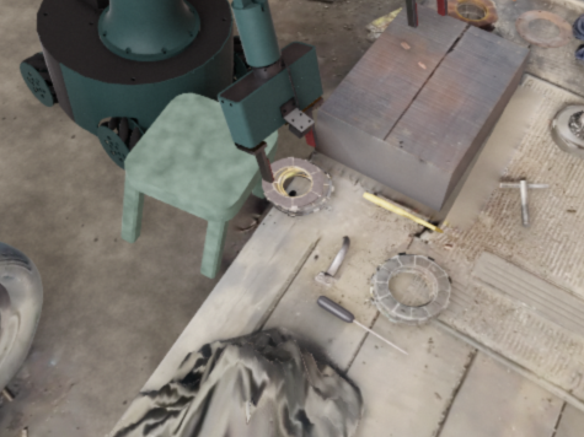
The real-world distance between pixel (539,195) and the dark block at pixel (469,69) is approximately 23.5 centimetres.
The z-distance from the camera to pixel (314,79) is 104.0 centimetres.
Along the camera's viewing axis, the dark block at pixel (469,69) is 123.0 centimetres out.
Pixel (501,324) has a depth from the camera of 106.1 centimetres.
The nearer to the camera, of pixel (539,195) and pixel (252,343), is pixel (252,343).
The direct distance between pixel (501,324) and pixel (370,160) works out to 31.7 centimetres.
